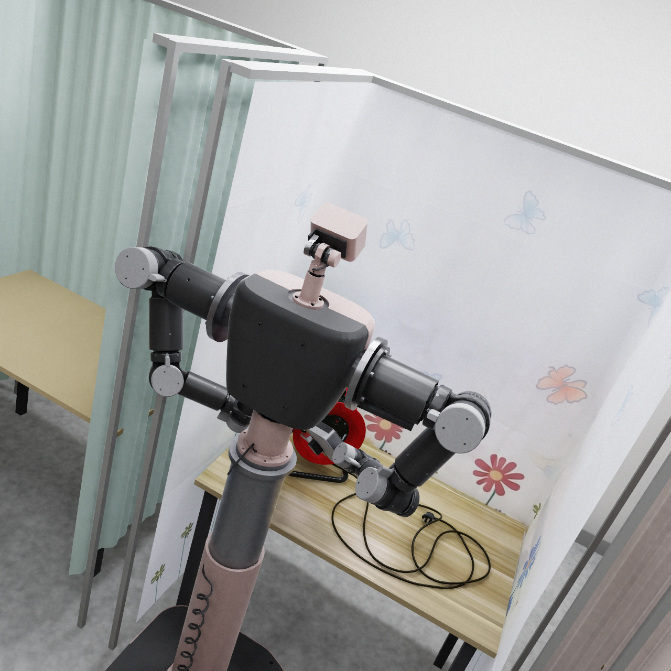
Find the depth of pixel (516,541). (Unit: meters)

2.23

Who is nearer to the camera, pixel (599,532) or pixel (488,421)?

pixel (488,421)

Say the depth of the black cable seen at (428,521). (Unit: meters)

2.18

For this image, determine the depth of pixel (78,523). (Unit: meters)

2.17

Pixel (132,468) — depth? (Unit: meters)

2.32

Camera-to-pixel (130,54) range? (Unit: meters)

2.36

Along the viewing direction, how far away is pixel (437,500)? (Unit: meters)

2.30

